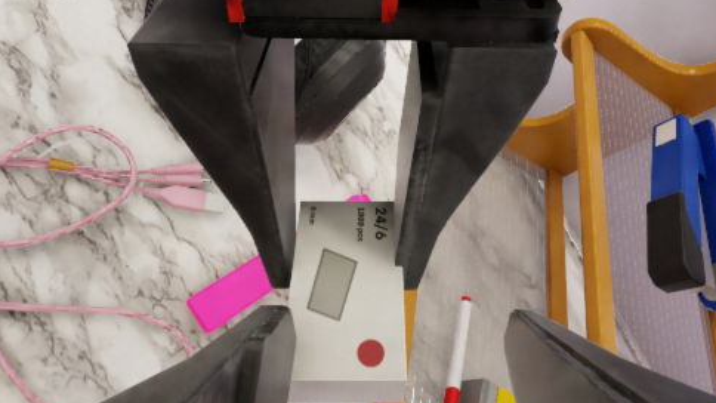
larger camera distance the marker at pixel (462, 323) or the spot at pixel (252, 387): The marker at pixel (462, 323)
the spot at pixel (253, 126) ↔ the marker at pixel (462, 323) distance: 32.8 cm
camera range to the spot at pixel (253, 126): 11.1 cm
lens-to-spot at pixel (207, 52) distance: 9.9 cm
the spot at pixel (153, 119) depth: 36.0 cm
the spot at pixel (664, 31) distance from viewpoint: 45.4 cm
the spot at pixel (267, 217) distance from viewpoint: 13.1 cm
